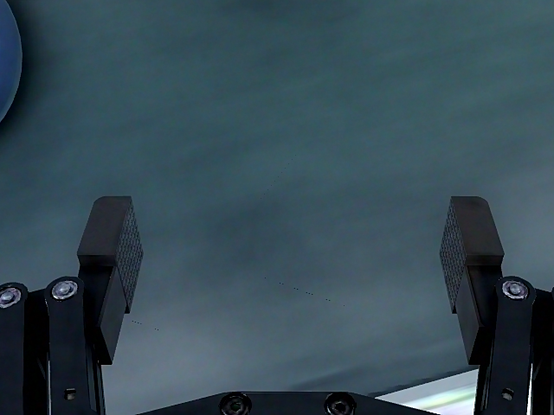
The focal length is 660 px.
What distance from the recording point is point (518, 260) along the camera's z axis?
7.92 inches

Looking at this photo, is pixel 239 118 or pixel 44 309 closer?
pixel 44 309

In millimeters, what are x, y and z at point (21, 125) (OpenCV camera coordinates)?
(-78, -25, 203)

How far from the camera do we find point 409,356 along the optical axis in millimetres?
203

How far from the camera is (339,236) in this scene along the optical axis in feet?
0.663

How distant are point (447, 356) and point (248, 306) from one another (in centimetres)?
6.3

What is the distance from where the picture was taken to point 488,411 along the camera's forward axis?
0.104 m

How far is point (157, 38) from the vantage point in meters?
0.201

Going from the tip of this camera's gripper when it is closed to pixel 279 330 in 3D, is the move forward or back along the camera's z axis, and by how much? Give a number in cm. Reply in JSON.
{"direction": "forward", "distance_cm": 5.5}

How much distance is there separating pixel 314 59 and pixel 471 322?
0.103 meters

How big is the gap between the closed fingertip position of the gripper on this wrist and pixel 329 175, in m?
0.057

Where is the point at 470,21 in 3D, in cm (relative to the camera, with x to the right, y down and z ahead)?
(5.9, -5.6, 19.9)

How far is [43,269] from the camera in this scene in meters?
0.204

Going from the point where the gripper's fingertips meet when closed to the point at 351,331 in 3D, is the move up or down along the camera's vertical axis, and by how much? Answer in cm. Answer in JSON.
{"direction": "down", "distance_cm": 3.2}

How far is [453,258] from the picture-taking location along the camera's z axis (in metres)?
0.141

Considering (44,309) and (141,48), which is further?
(141,48)

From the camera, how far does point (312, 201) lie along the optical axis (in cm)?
20.2

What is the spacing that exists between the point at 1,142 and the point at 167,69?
5.5 cm

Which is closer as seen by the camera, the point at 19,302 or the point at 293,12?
the point at 19,302

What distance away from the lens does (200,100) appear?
7.94 inches

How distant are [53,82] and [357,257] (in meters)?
0.107

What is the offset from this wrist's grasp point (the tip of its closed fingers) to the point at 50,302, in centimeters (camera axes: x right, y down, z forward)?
(-4.5, 1.2, -2.5)

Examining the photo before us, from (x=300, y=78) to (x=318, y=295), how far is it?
0.066 meters

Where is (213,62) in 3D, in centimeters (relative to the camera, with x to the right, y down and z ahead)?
(-1.9, -4.4, 20.1)
